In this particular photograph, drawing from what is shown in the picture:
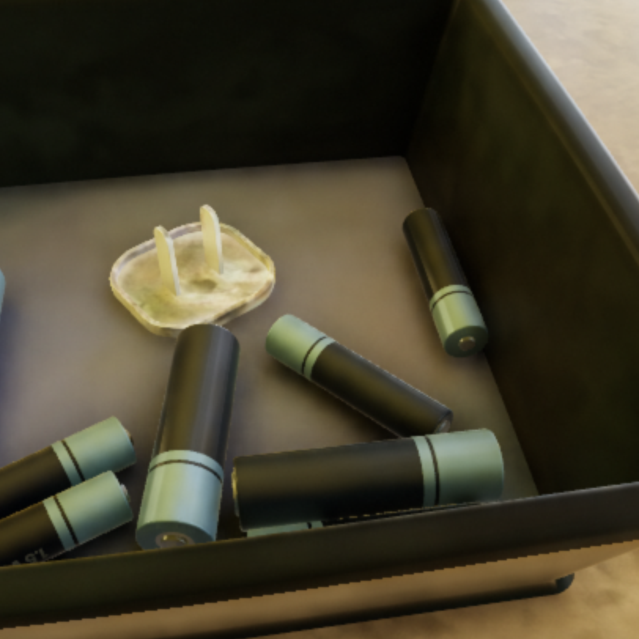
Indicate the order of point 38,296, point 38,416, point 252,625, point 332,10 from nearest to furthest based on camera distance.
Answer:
point 252,625 → point 38,416 → point 38,296 → point 332,10

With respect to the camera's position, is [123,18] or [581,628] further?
[123,18]

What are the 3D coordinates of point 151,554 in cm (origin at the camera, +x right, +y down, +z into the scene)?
(-2.1, 2.9, 9.3)

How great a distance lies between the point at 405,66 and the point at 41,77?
0.10 meters

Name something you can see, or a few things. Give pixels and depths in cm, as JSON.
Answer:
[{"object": "socket cap", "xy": [177, 298], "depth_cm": 18.9}]

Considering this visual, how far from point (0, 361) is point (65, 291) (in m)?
0.03

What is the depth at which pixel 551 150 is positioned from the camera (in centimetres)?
16.5

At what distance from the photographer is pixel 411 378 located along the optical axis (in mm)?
174

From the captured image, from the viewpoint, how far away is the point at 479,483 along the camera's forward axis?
0.463ft

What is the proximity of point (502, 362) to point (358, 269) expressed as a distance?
0.05 meters

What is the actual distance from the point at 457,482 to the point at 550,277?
4.7 centimetres

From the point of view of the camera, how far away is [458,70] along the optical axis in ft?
0.69

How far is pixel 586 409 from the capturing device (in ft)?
0.47

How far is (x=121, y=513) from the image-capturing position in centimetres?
14.0

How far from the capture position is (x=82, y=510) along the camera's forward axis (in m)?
0.14

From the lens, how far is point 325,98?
0.23 metres

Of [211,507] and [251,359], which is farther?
[251,359]

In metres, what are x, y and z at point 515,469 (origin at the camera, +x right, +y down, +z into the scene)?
(0.040, 0.031, 0.156)
